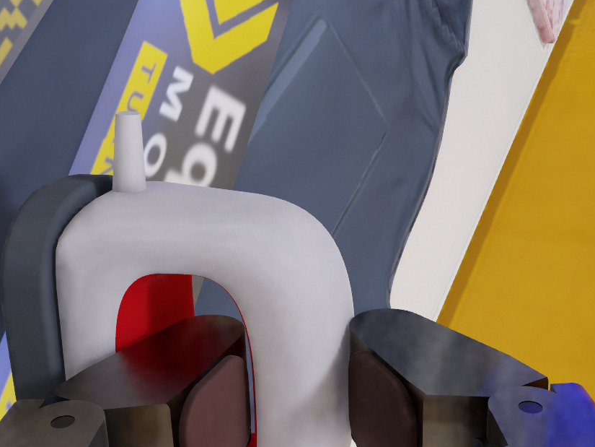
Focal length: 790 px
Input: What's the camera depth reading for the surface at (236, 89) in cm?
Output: 34.6 cm
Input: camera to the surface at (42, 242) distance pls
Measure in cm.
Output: 20.2 cm
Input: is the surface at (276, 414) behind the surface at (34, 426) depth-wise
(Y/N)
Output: Y
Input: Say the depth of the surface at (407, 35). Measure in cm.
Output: 48.2 cm
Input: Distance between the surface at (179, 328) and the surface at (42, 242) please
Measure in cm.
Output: 4.2 cm
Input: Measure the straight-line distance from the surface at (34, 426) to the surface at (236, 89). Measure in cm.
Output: 20.9 cm
